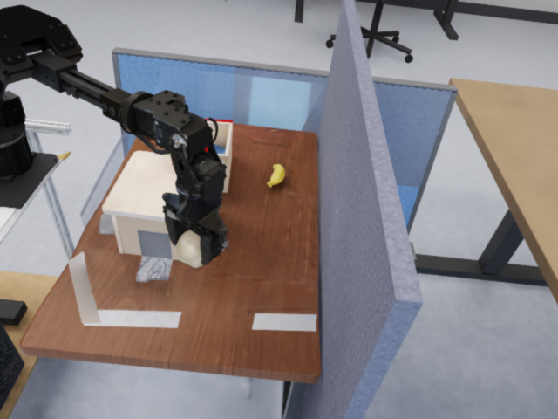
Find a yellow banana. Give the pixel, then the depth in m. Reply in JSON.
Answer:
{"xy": [278, 178], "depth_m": 0.850}

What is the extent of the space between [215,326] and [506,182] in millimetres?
689

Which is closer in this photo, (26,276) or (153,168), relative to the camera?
(153,168)

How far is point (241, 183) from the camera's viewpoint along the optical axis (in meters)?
0.858

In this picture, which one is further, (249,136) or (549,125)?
(549,125)

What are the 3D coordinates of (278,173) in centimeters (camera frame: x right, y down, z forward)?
(-0.1, -7.1, 85.6)

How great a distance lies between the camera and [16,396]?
1.050 metres

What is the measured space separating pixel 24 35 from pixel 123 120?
183mm

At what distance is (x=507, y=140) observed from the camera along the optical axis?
105.6 cm

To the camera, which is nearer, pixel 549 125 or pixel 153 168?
pixel 153 168

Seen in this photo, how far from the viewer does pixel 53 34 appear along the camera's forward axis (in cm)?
53.6

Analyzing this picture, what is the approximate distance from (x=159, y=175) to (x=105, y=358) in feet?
0.911

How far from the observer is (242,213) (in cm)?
79.6

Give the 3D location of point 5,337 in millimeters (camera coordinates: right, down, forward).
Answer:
(-629, 294, 1007)

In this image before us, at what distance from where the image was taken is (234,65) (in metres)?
1.067

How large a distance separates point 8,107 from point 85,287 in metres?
0.341

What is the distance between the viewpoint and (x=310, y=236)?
768mm

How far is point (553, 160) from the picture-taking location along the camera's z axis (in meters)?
1.010
